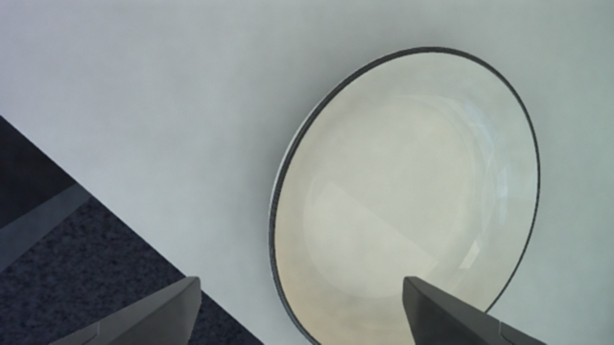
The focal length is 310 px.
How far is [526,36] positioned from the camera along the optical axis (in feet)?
0.71

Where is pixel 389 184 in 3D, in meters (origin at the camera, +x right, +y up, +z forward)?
(0.051, -0.007, 0.190)

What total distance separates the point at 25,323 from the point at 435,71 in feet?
3.60

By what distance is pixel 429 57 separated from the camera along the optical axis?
0.16 metres

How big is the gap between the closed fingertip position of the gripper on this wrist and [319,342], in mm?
67

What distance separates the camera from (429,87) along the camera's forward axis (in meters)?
0.18

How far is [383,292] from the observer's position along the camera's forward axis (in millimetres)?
203

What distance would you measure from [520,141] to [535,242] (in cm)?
12.3

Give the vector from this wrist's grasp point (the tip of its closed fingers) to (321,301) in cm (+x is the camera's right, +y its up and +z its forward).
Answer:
(1.1, -3.4, 7.3)

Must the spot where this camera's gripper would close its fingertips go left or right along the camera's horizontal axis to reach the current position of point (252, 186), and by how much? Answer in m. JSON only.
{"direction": "left", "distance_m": 0.028}

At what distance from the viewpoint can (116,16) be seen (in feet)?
0.43

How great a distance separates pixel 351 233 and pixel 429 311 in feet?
0.33

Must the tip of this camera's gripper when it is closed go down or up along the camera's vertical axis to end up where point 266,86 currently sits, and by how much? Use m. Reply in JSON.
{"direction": "up", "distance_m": 0.087}

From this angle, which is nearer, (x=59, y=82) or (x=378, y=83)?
(x=59, y=82)

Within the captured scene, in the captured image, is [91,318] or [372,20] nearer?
[372,20]

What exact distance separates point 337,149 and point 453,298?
0.10 m

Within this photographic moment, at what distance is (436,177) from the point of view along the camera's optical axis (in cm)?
20.2

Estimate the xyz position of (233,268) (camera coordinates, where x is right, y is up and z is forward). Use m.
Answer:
(-0.041, -0.054, 0.171)

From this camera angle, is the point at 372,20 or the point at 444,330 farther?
the point at 372,20

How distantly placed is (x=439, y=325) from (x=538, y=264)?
10.09 inches

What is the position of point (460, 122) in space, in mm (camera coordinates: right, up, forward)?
(99, 33, 199)

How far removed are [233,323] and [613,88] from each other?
1.05 m

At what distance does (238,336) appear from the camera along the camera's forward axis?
1006mm

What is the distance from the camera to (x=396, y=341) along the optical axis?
192 millimetres

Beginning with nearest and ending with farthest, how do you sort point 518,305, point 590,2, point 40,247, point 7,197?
point 7,197 → point 590,2 → point 518,305 → point 40,247

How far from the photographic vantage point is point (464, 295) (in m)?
0.21

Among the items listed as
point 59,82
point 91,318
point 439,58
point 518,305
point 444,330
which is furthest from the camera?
point 91,318
